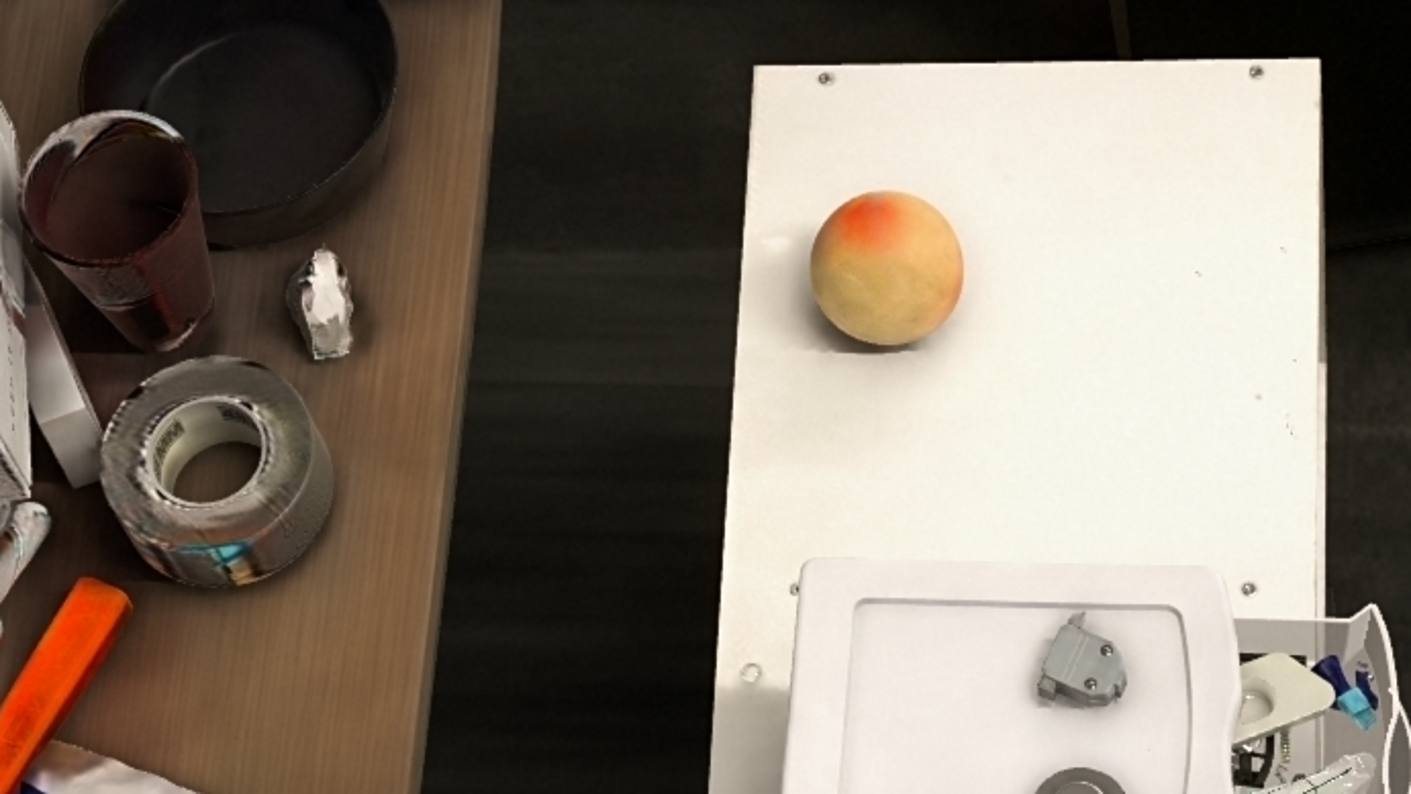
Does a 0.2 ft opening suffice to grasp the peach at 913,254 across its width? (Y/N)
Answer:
N.
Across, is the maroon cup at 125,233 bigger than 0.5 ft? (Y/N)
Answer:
N.
